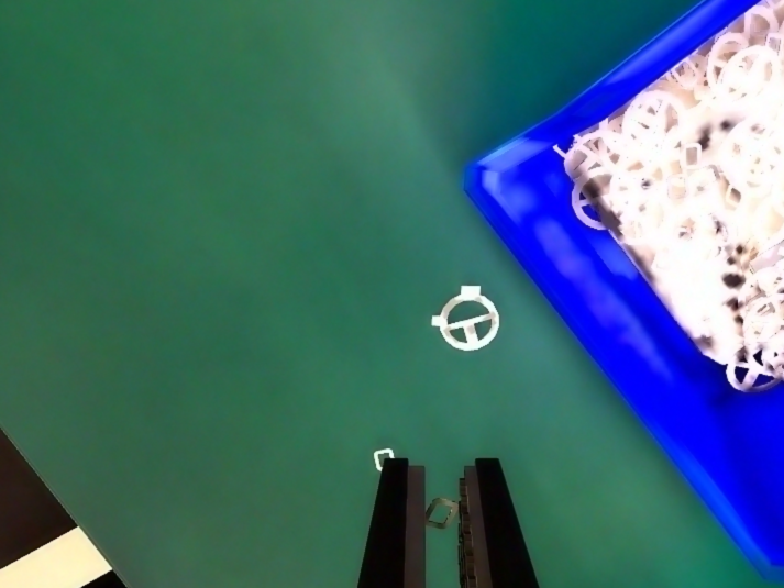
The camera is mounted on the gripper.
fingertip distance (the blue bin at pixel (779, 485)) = 8.9cm.
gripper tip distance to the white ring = 5.8cm.
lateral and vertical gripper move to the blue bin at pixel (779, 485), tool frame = 8.2cm right, then 1.7cm down.
